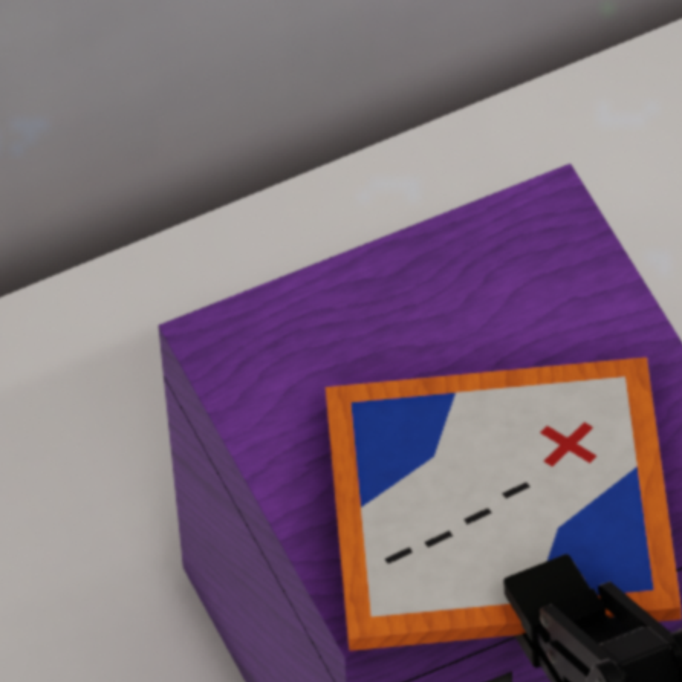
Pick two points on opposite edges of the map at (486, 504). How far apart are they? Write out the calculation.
Real size ~ 8.0 cm
Edge pixels: (336, 519), (664, 488)
Size in the image = sqrt((664 - 336)**2 + (519 - 488)**2) = 329 px
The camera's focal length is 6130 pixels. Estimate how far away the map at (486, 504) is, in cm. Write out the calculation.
Distance from the camera = focal length * real size / size in the image = 6130 * 8.0 / 329 = 149.1 cm
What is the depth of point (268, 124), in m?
1.741
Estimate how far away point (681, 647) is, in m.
1.403
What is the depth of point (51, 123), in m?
1.696
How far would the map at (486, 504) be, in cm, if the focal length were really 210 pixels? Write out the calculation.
Distance from the camera = focal length * real size / size in the image = 210 * 8.0 / 329 = 5.1 cm
